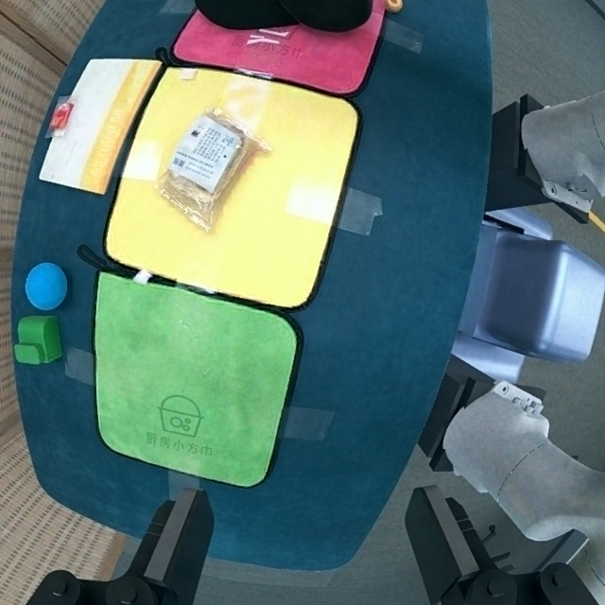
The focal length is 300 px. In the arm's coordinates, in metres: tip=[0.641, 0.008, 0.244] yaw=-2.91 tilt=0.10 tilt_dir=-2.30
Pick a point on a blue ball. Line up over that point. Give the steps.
Blue ball: pixel (48, 278)
Where the gripper would land: (286, 321)
Gap right in the image: about -0.309 m
Gap up in the image: about 0.067 m
Image right, in the arm's axes = (cos(yaw), sin(yaw)) = (cos(-2.91), sin(-2.91)) = (-0.973, -0.230)
Image up, in the arm's axes = (-sin(yaw), cos(yaw)) = (0.230, -0.973)
Move = gap right * image right + gap up * image up = -0.309 * (-0.973, -0.230) + 0.067 * (0.230, -0.973) = (0.316, 0.006) m
Target = tip + move = (0.641, 0.008) + (0.316, 0.006) = (0.957, 0.014) m
Length of the move = sqrt(0.316^2 + 0.006^2) = 0.316 m
Lined up before moving (within 0.02 m)? 0.316 >= 0.02, so no
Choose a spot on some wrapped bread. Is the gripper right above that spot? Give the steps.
Wrapped bread: pixel (186, 183)
Where the gripper would land: (286, 321)
Gap right in the image: about -0.111 m
Gap up in the image: about 0.163 m
Image right, in the arm's axes = (cos(yaw), sin(yaw)) = (cos(-2.91), sin(-2.91)) = (-0.973, -0.230)
Image up, in the arm's axes = (-sin(yaw), cos(yaw)) = (0.230, -0.973)
Move = gap right * image right + gap up * image up = -0.111 * (-0.973, -0.230) + 0.163 * (0.230, -0.973) = (0.145, -0.133) m
Target = tip + move = (0.641, 0.008) + (0.145, -0.133) = (0.786, -0.125) m
Length of the move = sqrt(0.145^2 + (-0.133)^2) = 0.197 m
Lined up (within 0.02 m)? 0.197 >= 0.02, so no
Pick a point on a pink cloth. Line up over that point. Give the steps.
Pink cloth: pixel (346, 75)
Where the gripper would land: (286, 321)
Gap right in the image: about 0.080 m
Gap up in the image: about 0.332 m
Image right, in the arm's axes = (cos(yaw), sin(yaw)) = (cos(-2.91), sin(-2.91)) = (-0.973, -0.230)
Image up, in the arm's axes = (-sin(yaw), cos(yaw)) = (0.230, -0.973)
Move = gap right * image right + gap up * image up = 0.080 * (-0.973, -0.230) + 0.332 * (0.230, -0.973) = (-0.001, -0.341) m
Target = tip + move = (0.641, 0.008) + (-0.001, -0.341) = (0.640, -0.333) m
Length of the move = sqrt((-0.001)^2 + (-0.341)^2) = 0.341 m
Lined up before moving (within 0.02 m)? 0.341 >= 0.02, so no
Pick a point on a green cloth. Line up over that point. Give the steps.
Green cloth: pixel (166, 390)
Where the gripper would land: (286, 321)
Gap right in the image: about -0.167 m
Gap up in the image: about -0.096 m
Image right, in the arm's axes = (cos(yaw), sin(yaw)) = (cos(-2.91), sin(-2.91)) = (-0.973, -0.230)
Image up, in the arm's axes = (-sin(yaw), cos(yaw)) = (0.230, -0.973)
Move = gap right * image right + gap up * image up = -0.167 * (-0.973, -0.230) + (-0.096) * (0.230, -0.973) = (0.140, 0.132) m
Target = tip + move = (0.641, 0.008) + (0.140, 0.132) = (0.781, 0.140) m
Length of the move = sqrt(0.140^2 + 0.132^2) = 0.192 m
Lined up before moving (within 0.02 m)? 0.192 >= 0.02, so no
